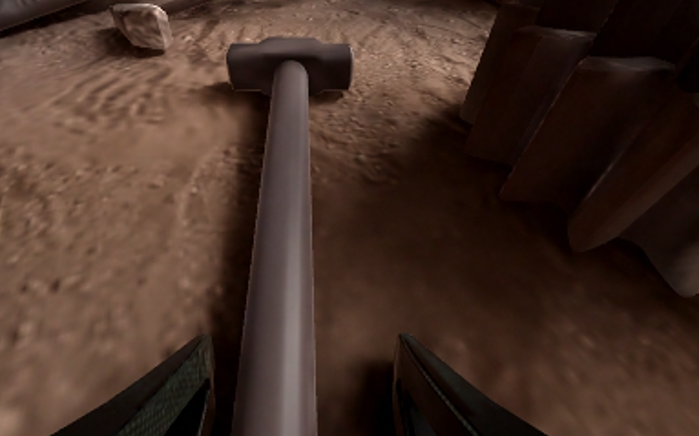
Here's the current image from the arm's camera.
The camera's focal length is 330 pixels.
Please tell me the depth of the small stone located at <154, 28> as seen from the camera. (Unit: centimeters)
21.9 cm.
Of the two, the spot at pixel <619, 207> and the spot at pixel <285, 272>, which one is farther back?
The spot at pixel <619, 207>.
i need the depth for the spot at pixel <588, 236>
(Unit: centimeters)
13.3 cm.
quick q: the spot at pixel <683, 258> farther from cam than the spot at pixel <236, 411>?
Yes.
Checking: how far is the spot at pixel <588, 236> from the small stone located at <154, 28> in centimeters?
28.2 cm.
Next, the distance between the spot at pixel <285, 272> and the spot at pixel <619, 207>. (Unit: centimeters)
11.4 cm.
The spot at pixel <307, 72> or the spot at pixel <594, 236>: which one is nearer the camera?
The spot at pixel <594, 236>.
